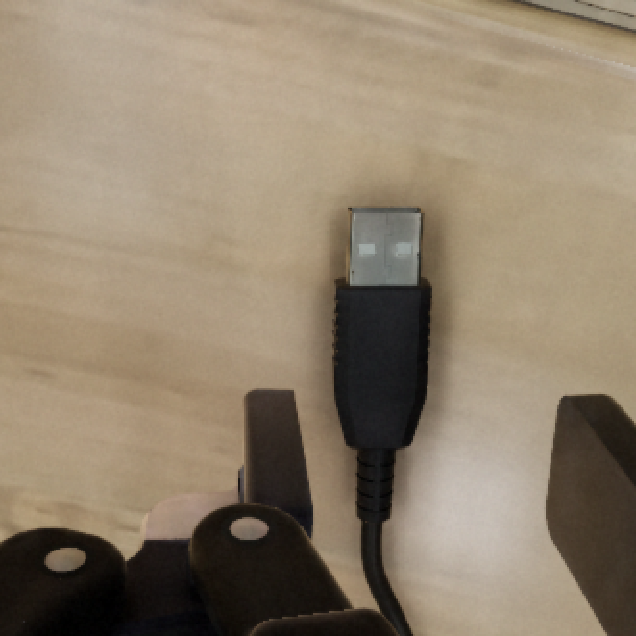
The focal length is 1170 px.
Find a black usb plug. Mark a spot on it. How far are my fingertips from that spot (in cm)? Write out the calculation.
Where the fingertips would meet: at (417, 445), depth ≈ 16.7 cm
Black usb plug: at (400, 342), depth ≈ 19.7 cm
Forward = object depth − fingertip depth = 19.7 − 16.7 = 3.0 cm
Right of the fingertips ≈ 0.2 cm
Down from the fingertips ≈ -1.5 cm
Straight-line distance = √(forward² + right² + down²) = √(3.0² + 0.2² + (-1.5)²) = 3.4 cm
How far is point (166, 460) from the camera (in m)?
0.214
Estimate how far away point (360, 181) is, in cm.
19.5
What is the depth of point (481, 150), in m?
0.193
